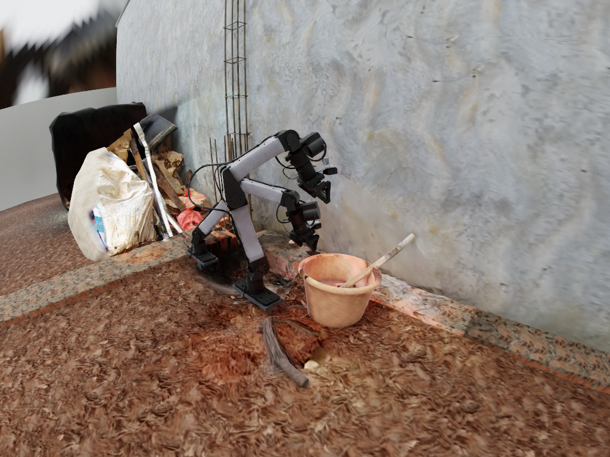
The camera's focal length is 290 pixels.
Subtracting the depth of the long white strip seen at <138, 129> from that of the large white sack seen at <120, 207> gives -1.7 ft.
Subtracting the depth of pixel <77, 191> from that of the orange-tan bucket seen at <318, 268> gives -0.9 ft.
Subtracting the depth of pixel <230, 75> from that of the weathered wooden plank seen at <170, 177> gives 1.9 ft.
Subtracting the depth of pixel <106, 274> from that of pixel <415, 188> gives -0.7 ft.
